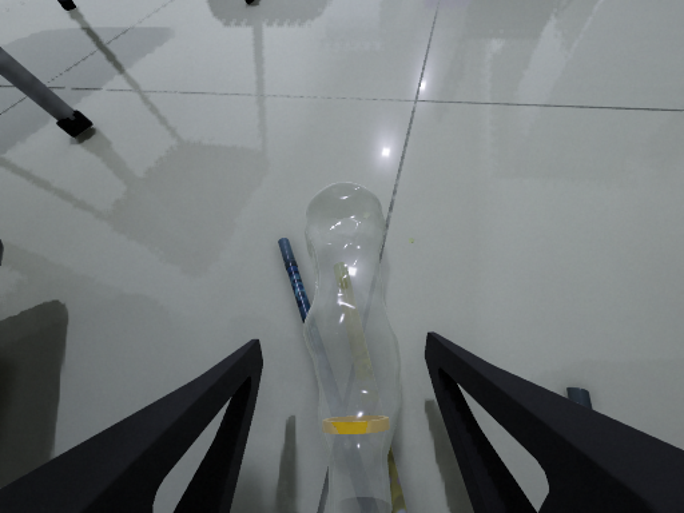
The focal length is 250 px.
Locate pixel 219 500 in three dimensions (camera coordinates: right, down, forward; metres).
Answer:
(-0.036, 0.071, 0.073)

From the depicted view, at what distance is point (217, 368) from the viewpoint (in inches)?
3.09

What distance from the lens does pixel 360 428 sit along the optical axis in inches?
3.90

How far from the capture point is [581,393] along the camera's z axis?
122 mm

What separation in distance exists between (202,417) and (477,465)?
0.083 m

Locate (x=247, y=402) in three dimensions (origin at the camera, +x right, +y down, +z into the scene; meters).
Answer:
(-0.035, 0.054, 0.092)

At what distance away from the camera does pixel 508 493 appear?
73 mm

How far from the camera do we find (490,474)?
3.00 inches

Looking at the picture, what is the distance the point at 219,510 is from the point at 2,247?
0.215m

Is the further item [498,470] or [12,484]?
[498,470]

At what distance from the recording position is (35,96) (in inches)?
10.90

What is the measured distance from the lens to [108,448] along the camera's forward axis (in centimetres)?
4.7

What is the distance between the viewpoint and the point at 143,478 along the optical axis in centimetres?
4.6

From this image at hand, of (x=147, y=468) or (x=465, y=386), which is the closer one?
(x=147, y=468)

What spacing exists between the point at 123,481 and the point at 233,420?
0.162ft

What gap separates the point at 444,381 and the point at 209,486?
3.33 inches

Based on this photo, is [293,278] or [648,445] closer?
[648,445]
